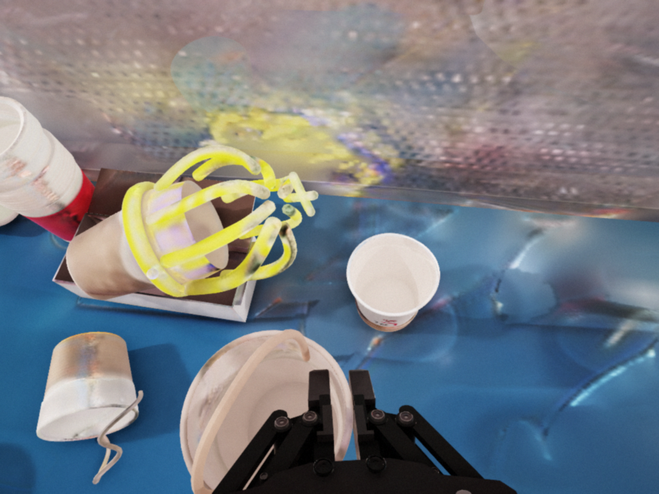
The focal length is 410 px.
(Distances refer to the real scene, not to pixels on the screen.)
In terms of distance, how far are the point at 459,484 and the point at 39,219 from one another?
41.0 centimetres

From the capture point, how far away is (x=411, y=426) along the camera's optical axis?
141mm

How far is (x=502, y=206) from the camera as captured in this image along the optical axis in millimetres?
412

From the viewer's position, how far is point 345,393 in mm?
157

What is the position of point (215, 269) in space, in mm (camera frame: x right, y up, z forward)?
(-89, -18, 323)

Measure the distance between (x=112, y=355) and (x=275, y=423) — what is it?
247mm

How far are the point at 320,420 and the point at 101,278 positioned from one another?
0.790 feet

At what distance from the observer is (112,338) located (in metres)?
0.342

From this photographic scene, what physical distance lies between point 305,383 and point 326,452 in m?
0.091

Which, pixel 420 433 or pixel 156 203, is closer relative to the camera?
pixel 420 433

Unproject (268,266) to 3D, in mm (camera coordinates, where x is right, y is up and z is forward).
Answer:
(-50, -16, 336)

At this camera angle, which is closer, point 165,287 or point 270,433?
point 270,433

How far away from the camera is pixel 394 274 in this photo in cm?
37.9

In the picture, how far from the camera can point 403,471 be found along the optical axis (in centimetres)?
12.1

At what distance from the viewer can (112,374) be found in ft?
1.047

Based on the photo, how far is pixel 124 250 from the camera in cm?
30.2

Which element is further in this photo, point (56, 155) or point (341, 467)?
point (56, 155)
